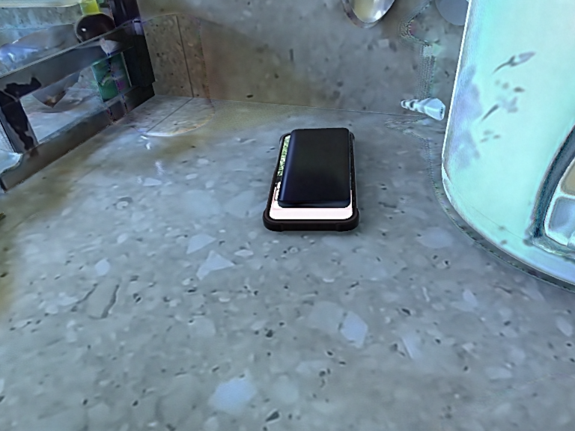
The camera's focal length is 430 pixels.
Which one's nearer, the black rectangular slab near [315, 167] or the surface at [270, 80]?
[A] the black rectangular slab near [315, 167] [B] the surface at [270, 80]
A
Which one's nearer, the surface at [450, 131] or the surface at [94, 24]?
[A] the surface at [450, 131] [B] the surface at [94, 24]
A
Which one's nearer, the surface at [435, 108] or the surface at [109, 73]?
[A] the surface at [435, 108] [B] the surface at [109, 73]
A
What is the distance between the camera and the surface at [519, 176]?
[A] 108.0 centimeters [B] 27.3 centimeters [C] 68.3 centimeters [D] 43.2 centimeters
B
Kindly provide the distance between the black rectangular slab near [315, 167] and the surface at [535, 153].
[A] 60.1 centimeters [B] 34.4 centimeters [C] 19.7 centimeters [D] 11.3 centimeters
C
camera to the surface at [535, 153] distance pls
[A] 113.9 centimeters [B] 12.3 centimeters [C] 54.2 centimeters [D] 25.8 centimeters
D
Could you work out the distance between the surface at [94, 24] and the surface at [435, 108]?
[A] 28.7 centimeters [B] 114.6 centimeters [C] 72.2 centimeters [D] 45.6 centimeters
D
